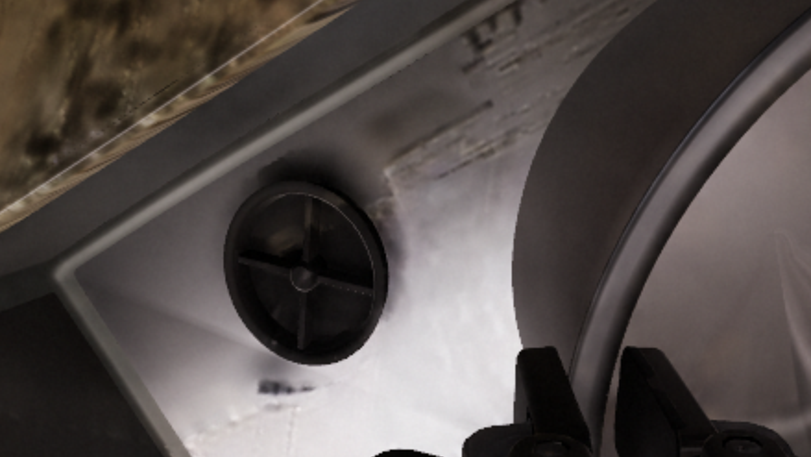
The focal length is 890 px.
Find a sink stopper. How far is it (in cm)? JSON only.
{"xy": [298, 243], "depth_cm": 43.6}
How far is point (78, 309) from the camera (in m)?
0.487
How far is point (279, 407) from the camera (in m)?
0.487
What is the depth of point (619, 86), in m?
0.211
